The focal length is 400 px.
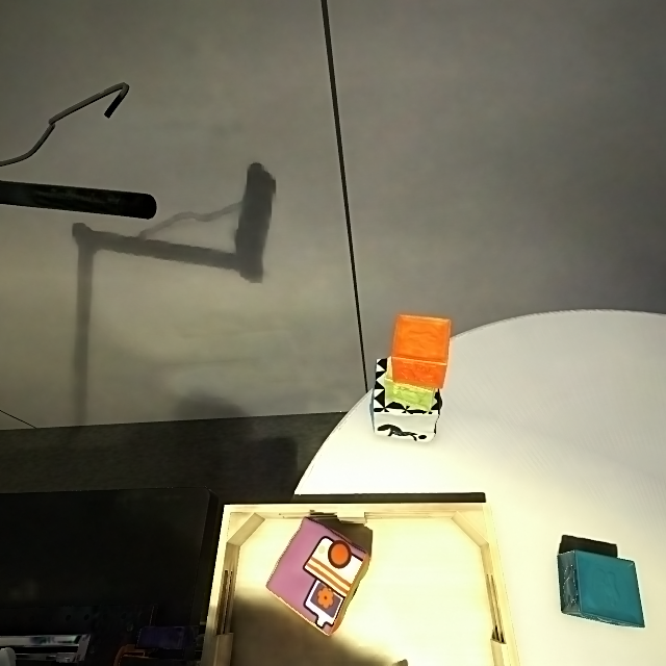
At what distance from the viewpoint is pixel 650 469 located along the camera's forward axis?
48.6 centimetres

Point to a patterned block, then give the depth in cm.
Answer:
(399, 416), 48.2 cm

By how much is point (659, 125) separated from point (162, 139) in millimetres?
846

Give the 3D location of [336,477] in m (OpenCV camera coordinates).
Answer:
(0.005, 0.189, 0.526)

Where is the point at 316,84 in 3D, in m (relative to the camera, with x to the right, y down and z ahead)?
(-0.025, -0.384, 0.623)

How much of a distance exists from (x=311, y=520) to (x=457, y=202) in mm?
660

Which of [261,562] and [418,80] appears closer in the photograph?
[261,562]

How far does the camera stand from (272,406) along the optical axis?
1.65 metres

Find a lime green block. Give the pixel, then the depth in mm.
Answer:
(396, 393), 468 mm

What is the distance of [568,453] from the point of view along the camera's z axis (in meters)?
0.51

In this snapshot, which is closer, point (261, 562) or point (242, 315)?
point (261, 562)

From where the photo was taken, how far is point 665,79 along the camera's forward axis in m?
0.62

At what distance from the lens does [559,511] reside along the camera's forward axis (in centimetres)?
47.3

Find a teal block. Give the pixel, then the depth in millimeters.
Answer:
[585,579], 393 millimeters

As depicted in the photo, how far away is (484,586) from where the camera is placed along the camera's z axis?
0.44 meters

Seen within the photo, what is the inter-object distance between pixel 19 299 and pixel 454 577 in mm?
1195

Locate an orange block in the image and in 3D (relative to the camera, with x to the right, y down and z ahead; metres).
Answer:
(414, 339), at (0.083, 0.007, 0.409)

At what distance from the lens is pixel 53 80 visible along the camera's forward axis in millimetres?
616

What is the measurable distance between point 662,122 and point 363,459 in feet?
2.44

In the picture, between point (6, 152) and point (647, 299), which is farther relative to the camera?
point (647, 299)

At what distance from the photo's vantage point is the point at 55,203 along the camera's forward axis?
1.509ft
